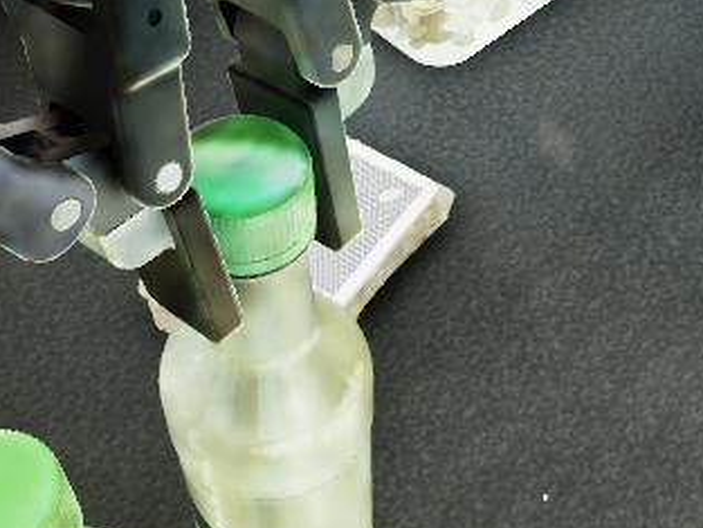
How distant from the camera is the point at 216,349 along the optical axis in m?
0.26

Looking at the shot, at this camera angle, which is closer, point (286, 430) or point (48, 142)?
point (48, 142)

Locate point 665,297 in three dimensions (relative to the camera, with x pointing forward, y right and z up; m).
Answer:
(0.440, 0.105, -0.011)

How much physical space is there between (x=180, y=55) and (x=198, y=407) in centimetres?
10.0

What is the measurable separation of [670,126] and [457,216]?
0.09m

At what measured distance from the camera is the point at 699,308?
1.434 feet

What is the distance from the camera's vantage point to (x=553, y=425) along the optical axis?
1.354ft

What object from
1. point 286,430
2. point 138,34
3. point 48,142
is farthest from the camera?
point 286,430

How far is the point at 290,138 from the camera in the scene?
233 mm

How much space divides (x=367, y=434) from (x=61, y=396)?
0.17m

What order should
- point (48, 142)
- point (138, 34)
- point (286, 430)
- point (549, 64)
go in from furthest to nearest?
1. point (549, 64)
2. point (286, 430)
3. point (48, 142)
4. point (138, 34)

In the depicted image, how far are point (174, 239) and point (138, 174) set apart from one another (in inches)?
0.91

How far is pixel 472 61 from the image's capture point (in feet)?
1.66

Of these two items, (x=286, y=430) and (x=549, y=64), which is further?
(x=549, y=64)

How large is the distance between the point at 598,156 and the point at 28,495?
30.5 cm

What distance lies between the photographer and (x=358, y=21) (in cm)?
22.8

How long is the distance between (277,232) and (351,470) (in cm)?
8.3

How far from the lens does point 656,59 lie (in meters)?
0.50

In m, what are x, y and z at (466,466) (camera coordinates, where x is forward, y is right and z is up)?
(0.405, 0.035, -0.063)

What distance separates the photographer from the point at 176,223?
0.21 metres

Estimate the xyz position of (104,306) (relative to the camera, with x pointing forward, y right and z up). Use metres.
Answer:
(0.443, -0.085, -0.015)

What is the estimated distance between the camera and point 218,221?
0.22m
